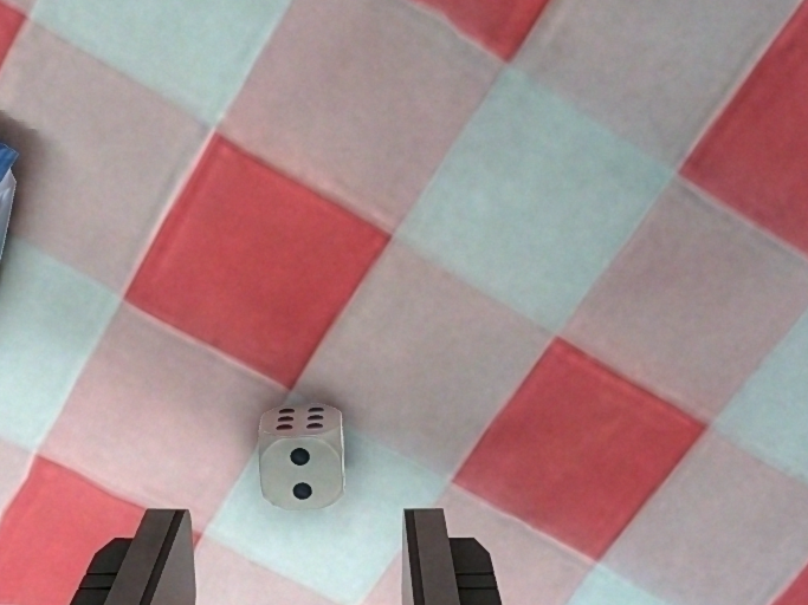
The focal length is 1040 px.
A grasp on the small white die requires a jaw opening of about 0.7 inches.
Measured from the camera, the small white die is 8.3 inches away.
